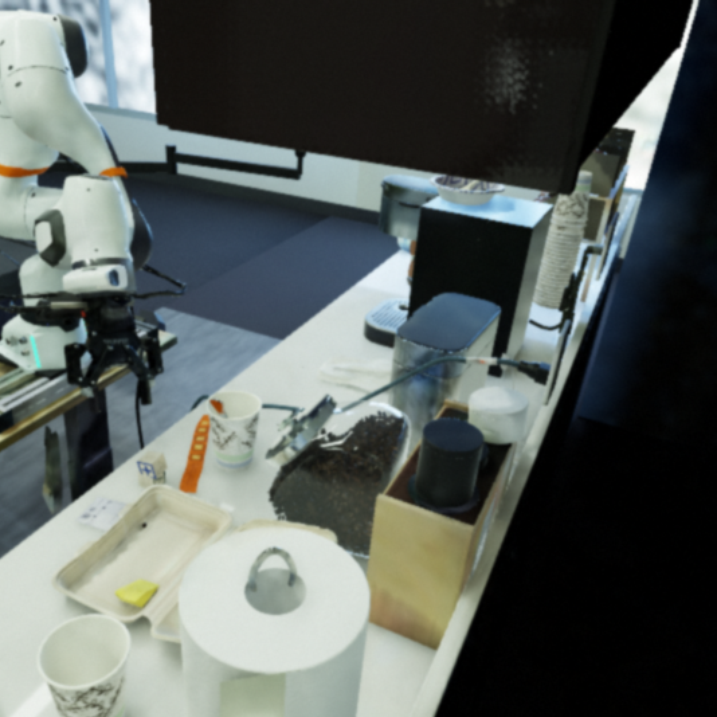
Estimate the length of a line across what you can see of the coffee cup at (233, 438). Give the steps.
Actual size ≈ 13.3 cm
Endpoints: (233, 391), (233, 472)
Apparent size = 472 - 391 = 81 px
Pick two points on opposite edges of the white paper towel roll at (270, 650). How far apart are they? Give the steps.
Actual size ≈ 12.6 cm
Endpoints: (181, 650), (365, 650)
Apparent size = 365 - 181 = 184 px
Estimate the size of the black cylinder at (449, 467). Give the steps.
Actual size ≈ 10.7 cm
Endpoints: (437, 512), (463, 421)
Apparent size = √((463 - 437)² + (512 - 421)²) = 95 px
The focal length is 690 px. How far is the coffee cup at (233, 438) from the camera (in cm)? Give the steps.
Depth = focal length · actual size / apparent size = 690 · 13.3 / 81 = 113.3 cm
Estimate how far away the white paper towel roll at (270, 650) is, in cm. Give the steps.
Depth = focal length · actual size / apparent size = 690 · 12.6 / 184 = 47.2 cm
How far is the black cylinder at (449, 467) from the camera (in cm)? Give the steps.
Depth = focal length · actual size / apparent size = 690 · 10.7 / 95 = 77.7 cm
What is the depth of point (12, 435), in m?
1.389
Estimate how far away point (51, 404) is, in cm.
148.8
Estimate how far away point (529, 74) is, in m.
0.433
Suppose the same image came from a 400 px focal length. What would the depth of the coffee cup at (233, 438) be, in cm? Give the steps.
Depth = focal length · actual size / apparent size = 400 · 13.3 / 81 = 65.7 cm
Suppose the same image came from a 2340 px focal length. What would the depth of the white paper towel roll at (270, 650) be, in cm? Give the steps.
Depth = focal length · actual size / apparent size = 2340 · 12.6 / 184 = 160.2 cm
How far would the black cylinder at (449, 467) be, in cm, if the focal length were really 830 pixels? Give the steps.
Depth = focal length · actual size / apparent size = 830 · 10.7 / 95 = 93.5 cm
